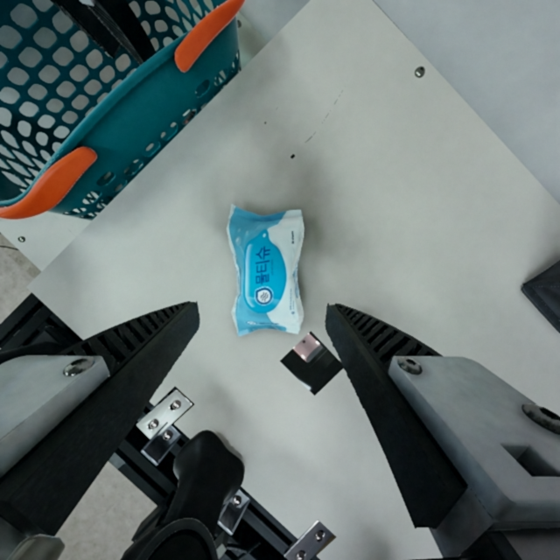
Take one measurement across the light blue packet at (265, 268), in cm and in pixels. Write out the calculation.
Actual size ≈ 13.6 cm
Edges: (265, 216), (265, 328)
Size in the image = 328 - 216 = 112 px
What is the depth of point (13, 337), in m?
0.223
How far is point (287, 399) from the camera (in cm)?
22.8
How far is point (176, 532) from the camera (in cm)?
14.5
